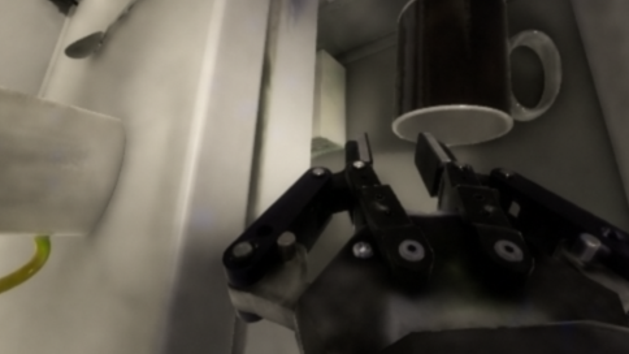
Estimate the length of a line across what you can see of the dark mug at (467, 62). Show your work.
Actual span ≈ 12.5 cm
Opposite edges: (395, 59), (561, 68)
Span in the image = √((561 − 395)² + (68 − 59)²) = 166 px
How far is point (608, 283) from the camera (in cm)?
8.1
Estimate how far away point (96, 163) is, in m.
0.161
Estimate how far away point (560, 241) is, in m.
0.097
